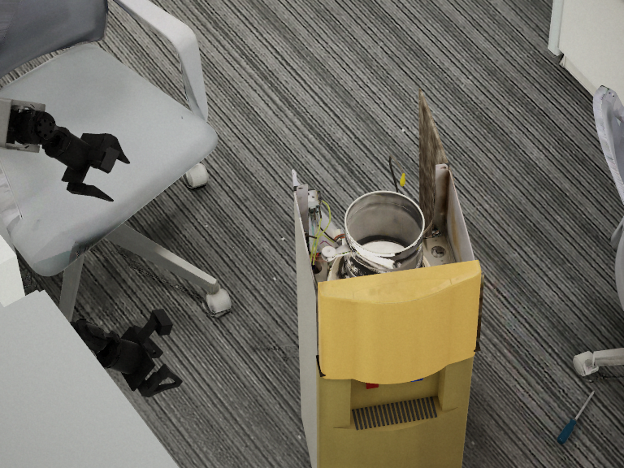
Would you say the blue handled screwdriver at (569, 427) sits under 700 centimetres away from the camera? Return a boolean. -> True
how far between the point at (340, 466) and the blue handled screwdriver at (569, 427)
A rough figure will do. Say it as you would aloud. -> Sixty-three centimetres.
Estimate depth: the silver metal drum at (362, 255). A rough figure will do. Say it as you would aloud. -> Three hundred ninety-seven centimetres.
